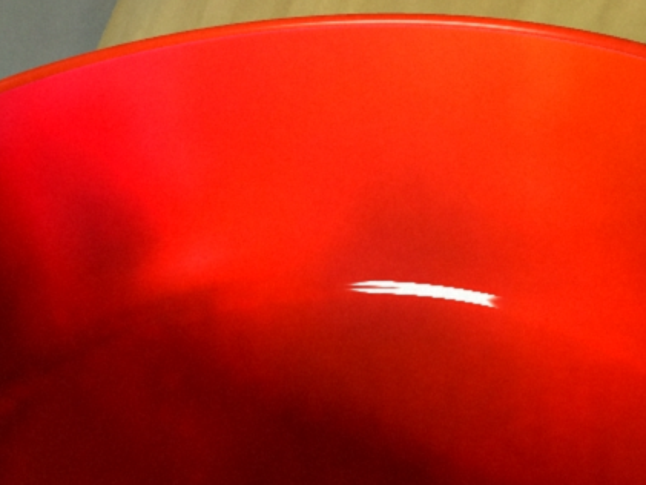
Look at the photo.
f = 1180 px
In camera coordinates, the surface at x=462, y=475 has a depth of 13.1 centimeters.
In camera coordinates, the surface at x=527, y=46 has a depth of 10.8 centimeters.
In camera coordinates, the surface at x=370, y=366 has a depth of 12.8 centimeters.
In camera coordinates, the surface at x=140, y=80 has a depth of 11.2 centimeters.
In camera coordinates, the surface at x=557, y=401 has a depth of 12.0 centimeters.
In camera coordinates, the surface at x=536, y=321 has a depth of 11.9 centimeters.
